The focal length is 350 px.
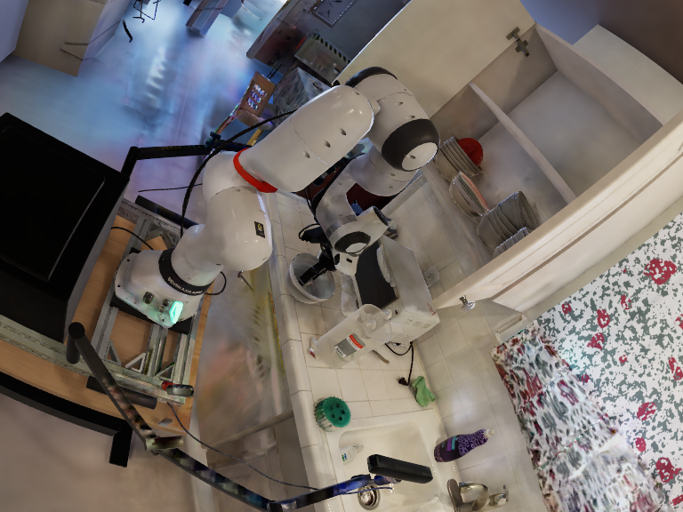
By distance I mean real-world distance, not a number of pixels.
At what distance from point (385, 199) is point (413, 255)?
1319 mm

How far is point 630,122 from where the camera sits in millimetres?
831

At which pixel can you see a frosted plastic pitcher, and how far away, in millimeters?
(349, 344), 965 millimeters

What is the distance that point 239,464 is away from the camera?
1.094 metres

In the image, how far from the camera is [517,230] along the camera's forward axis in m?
1.066

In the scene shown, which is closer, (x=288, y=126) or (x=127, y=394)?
(x=288, y=126)

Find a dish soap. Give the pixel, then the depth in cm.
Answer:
(445, 451), 105.7 cm

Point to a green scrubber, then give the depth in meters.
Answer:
(337, 417), 0.886 meters

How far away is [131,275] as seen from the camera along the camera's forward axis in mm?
684

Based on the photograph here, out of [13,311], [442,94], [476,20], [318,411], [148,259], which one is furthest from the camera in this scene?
[442,94]

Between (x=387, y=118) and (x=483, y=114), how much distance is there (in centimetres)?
99.4

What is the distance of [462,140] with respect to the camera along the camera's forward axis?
128.1 centimetres

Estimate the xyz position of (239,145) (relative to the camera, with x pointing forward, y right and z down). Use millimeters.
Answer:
(1079, -332, -361)

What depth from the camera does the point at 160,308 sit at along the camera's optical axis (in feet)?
2.341

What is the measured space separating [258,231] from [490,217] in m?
0.859

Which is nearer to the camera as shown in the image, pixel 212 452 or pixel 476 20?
pixel 476 20

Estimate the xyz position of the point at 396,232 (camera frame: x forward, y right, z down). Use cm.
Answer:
(164.4, 25.7, -11.1)

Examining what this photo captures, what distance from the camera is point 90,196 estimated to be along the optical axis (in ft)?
1.858

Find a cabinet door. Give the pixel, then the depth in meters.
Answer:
(489, 287), 0.757 meters

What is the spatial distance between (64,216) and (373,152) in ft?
2.020

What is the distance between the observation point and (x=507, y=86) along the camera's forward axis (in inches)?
47.19
